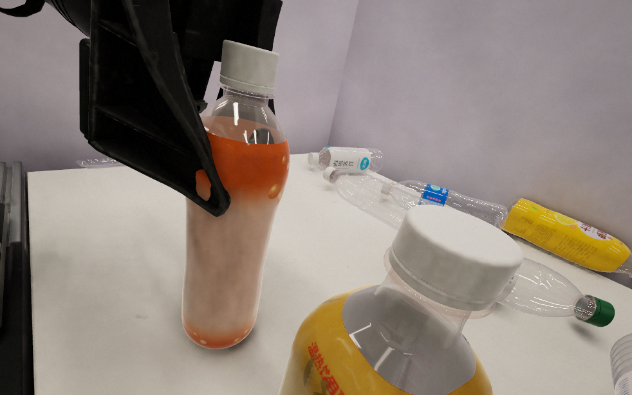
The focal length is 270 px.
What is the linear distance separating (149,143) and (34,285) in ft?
0.69

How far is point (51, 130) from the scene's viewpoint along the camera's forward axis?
43.0cm

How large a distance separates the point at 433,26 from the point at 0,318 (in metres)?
0.84

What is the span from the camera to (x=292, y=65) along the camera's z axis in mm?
716

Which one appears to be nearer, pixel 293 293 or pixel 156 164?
pixel 156 164

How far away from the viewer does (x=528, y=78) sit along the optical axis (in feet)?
1.83

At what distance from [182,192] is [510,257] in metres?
0.15

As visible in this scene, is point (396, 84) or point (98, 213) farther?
point (396, 84)

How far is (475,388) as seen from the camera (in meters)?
0.08

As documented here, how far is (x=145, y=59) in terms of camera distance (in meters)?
0.11

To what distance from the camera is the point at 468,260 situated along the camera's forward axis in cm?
6.5

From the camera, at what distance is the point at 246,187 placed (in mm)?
145

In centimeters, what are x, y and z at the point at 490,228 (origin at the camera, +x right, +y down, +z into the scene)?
(5.0, 1.0, 8.2)

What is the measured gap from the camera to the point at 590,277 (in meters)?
0.47

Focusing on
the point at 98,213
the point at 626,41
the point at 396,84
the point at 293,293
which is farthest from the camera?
the point at 396,84

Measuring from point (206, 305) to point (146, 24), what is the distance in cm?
16.6

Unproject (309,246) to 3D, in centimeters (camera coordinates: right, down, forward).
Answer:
(-1.4, 7.3, 37.2)
